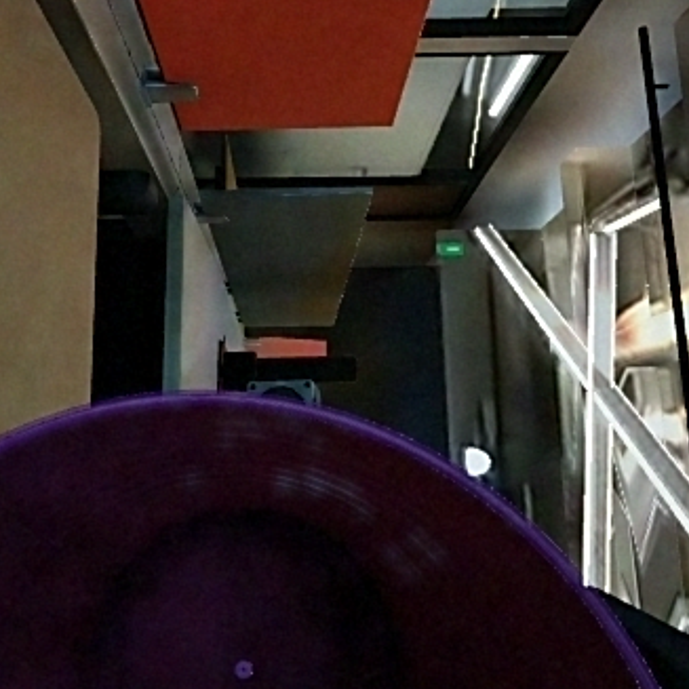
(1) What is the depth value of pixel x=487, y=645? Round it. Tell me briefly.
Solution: About 0.10 m.
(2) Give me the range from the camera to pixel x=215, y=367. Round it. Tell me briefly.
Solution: 1.77 m, roughly.
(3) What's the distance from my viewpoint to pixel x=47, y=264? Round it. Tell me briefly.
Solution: 0.73 m from the camera.
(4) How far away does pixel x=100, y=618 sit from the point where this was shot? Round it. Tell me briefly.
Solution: Estimated at 0.14 m.
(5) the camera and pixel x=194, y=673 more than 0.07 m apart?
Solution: Yes
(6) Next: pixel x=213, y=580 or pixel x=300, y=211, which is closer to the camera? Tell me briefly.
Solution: Pixel x=213, y=580 is nearer.
